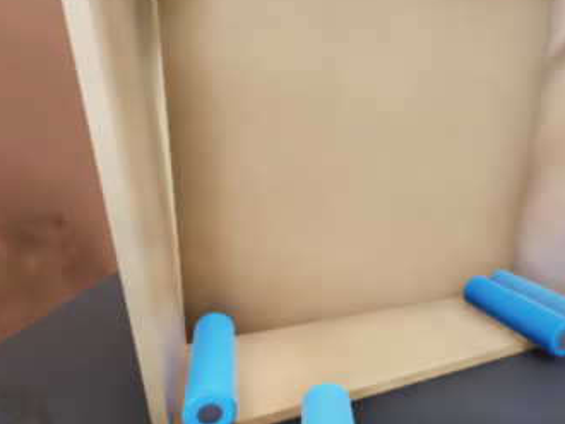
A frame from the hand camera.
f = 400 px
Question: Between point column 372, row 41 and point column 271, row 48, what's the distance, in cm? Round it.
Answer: roughly 4cm

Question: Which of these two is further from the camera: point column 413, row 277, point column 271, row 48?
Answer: point column 413, row 277

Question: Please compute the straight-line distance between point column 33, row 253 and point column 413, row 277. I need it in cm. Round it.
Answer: roughly 45cm

